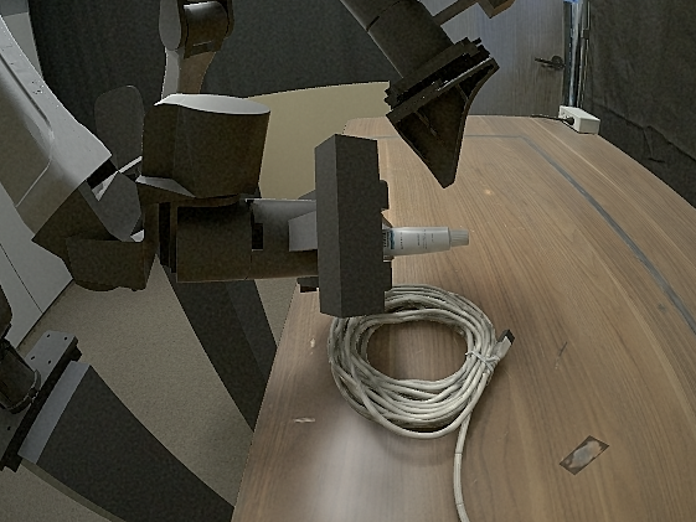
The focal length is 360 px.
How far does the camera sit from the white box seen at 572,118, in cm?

around 83.5 cm

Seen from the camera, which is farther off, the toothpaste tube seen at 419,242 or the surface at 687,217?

the surface at 687,217

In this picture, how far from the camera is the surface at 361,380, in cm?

around 28.0 cm

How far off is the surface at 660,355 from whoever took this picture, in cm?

around 26.3 cm

